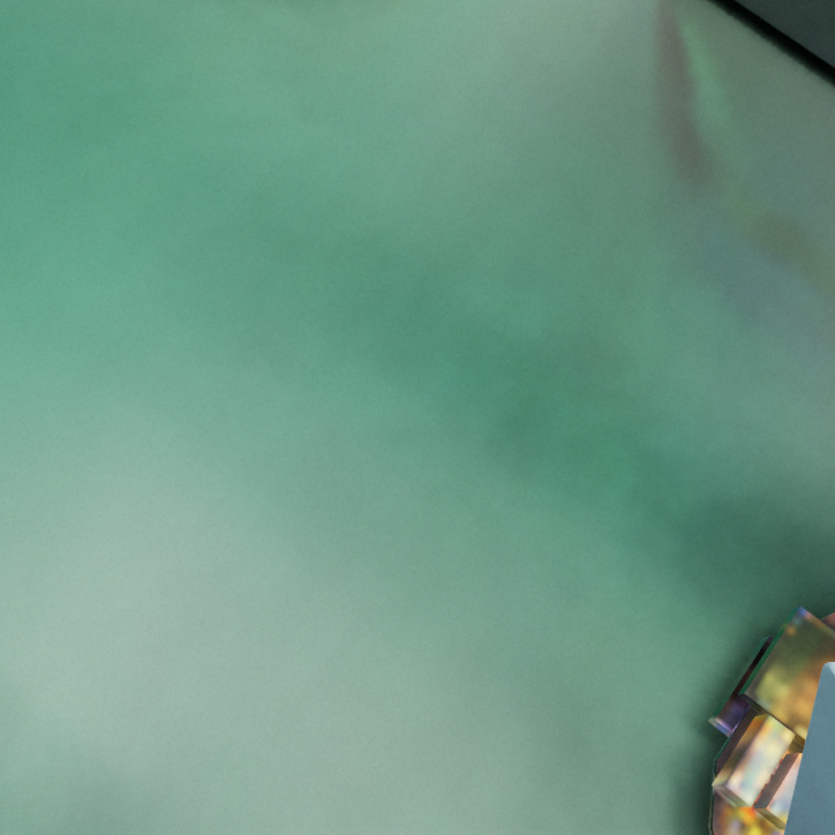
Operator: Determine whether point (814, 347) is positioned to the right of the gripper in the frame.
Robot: yes
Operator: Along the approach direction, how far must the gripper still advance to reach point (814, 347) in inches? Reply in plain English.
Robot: The fingertips would draw even with point (814, 347) after a forward move of 4 inches.
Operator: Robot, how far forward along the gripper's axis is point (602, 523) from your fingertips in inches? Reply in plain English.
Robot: Only counting the approach direction, point (602, 523) is forward of the fingertip plane by 3 inches.
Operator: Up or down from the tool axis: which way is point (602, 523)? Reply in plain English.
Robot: In the end effector's frame, the vertical direction toward point (602, 523) is down.
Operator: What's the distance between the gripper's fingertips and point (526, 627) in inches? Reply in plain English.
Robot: The Euclidean distance from the gripper fingertips to point (526, 627) is 3 inches.
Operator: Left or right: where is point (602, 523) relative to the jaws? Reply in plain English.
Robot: Point (602, 523) lies to the gripper's right.
